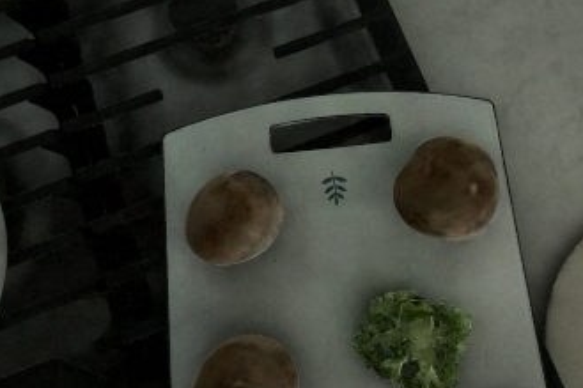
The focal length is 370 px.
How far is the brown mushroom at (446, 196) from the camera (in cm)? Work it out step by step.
Physical span ≈ 5.5 cm
Endpoints: (446, 135), (446, 240)
Span in the image = 240 − 135 = 105 px
Distance = focal length × physical span ÷ span in the image = 370 × 5.5 ÷ 105 = 19.4 cm
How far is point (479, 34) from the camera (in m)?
0.309
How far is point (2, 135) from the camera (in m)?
0.309
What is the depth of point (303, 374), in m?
0.216
